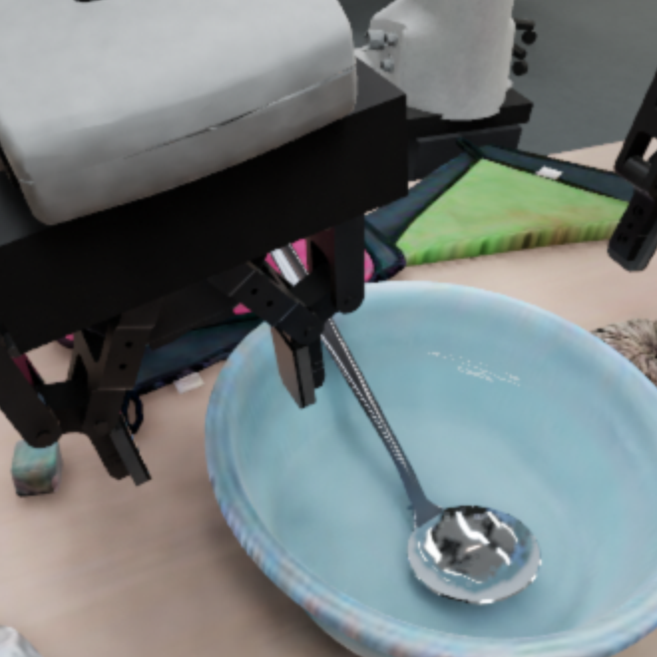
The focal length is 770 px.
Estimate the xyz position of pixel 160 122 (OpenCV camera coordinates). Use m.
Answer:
(-0.027, -0.033, 0.125)

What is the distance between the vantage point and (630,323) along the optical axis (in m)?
0.593

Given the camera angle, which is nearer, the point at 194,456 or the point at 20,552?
the point at 20,552

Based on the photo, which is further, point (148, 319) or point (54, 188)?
point (148, 319)

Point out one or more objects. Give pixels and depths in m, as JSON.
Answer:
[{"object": "silver ladle", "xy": [357, 385], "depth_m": 0.458}, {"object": "small block", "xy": [46, 462], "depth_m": 0.447}]

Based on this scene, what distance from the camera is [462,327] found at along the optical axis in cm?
50.2

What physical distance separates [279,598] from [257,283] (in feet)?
0.772

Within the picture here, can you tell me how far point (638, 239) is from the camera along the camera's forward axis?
0.391 m

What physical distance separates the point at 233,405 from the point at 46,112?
29.7cm

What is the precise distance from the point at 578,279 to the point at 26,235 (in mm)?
615

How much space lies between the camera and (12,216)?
14.1 centimetres

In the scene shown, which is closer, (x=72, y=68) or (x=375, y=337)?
(x=72, y=68)

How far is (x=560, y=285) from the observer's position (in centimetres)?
67.7

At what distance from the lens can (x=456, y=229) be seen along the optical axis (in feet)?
2.278

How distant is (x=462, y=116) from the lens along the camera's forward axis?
88.1cm

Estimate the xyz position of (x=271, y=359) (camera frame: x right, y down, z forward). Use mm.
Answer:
(-34, 18, 451)

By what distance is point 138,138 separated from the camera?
0.124 m
